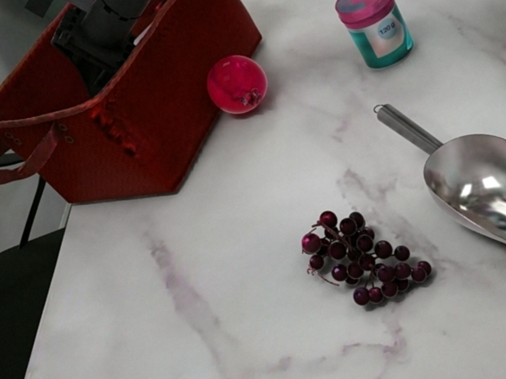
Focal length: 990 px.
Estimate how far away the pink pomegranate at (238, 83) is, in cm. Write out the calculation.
Real size ≈ 7.8 cm
Edge pixels: (210, 97), (263, 71)
Apparent size = √((263 - 210)² + (97 - 71)²) = 59 px
Distance from the camera = focal length × real size / apparent size = 990 × 7.8 / 59 = 130.9 cm
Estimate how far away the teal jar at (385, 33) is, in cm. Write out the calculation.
Real size ≈ 6.7 cm
Edge pixels: (357, 48), (405, 23)
Apparent size = √((405 - 357)² + (48 - 23)²) = 54 px
Distance from the camera = focal length × real size / apparent size = 990 × 6.7 / 54 = 122.8 cm
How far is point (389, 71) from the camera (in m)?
1.25
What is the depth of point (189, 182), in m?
1.28
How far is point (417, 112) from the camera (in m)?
1.15
